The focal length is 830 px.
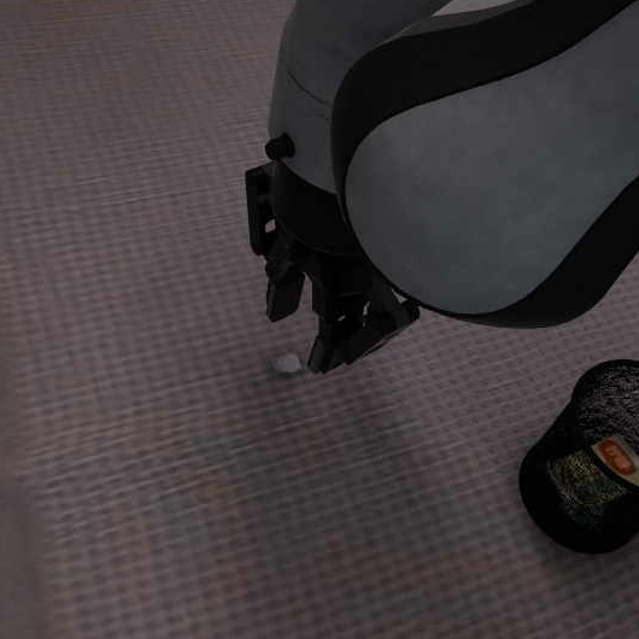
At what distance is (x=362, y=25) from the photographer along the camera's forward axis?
31.0 centimetres

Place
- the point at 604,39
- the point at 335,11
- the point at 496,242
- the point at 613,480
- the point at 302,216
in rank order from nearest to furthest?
the point at 604,39, the point at 496,242, the point at 335,11, the point at 302,216, the point at 613,480

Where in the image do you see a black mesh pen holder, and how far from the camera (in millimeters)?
(615, 534), 511 millimeters

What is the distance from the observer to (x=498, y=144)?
0.21 metres

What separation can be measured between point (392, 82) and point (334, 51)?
11.3 centimetres

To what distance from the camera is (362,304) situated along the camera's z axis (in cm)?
48.4

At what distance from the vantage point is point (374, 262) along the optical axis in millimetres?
256

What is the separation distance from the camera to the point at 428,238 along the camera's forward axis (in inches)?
9.08

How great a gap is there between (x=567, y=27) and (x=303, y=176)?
199mm

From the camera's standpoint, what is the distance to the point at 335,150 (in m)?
0.25

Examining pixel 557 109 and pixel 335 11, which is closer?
pixel 557 109

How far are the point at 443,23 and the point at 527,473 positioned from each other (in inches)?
15.23

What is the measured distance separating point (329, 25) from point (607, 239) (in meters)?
0.16

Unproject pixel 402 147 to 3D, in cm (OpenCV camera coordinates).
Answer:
(2.2, -4.7, 22.4)

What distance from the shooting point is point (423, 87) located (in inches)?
8.56

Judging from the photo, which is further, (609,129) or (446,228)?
(446,228)

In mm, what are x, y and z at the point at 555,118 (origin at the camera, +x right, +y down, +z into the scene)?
(57, -49, 200)

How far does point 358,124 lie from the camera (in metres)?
0.23
